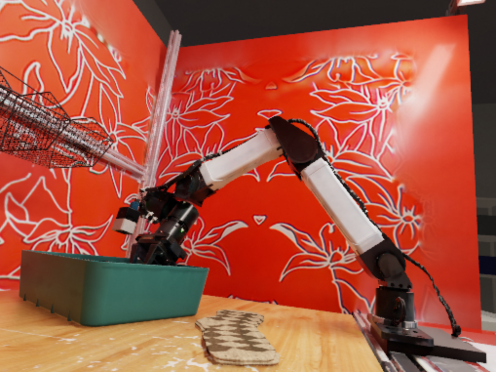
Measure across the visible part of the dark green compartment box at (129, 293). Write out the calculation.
Real size ~ 32.3 cm
Edges: (19, 285), (200, 299)
Apparent size = sqrt((200 - 19)**2 + (299 - 285)**2) = 182 px
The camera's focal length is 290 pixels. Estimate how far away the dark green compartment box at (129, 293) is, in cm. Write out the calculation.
Depth = focal length * real size / apparent size = 290 * 32.3 / 182 = 51.5 cm
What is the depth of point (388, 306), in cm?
50.2
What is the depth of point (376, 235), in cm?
52.4
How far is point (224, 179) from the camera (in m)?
0.641
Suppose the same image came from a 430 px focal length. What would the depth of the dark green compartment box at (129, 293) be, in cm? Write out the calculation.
Depth = focal length * real size / apparent size = 430 * 32.3 / 182 = 76.3 cm
